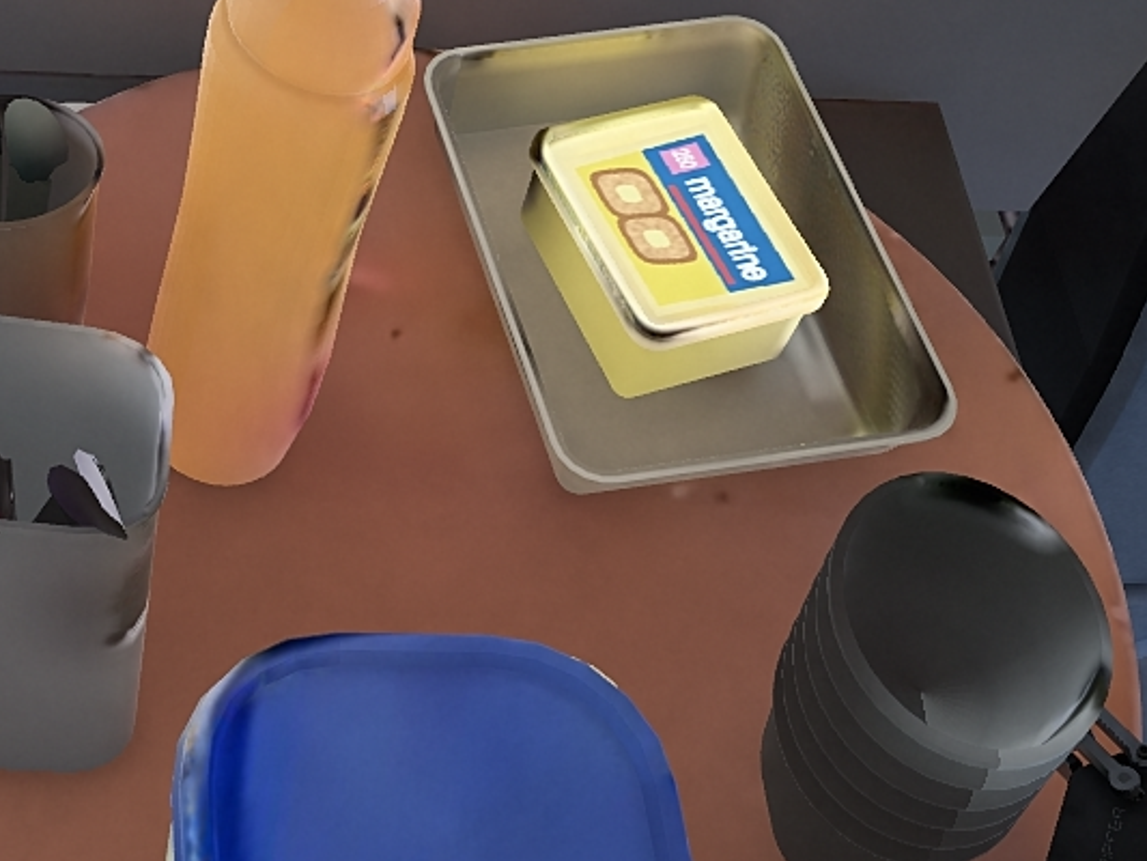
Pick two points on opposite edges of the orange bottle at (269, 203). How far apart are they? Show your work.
Actual size ≈ 7.1 cm
Opposite edges: (185, 178), (361, 231)
Size in the image = √((361 - 185)² + (231 - 178)²) = 184 px
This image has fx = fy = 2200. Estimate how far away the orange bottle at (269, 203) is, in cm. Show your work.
Depth = focal length · actual size / size in the image = 2200 · 7.1 / 184 = 84.9 cm
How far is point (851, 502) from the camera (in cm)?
100.8
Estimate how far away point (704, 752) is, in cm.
92.3
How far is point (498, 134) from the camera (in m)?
1.11
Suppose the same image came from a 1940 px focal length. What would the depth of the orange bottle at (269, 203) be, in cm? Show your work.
Depth = focal length · actual size / size in the image = 1940 · 7.1 / 184 = 74.9 cm
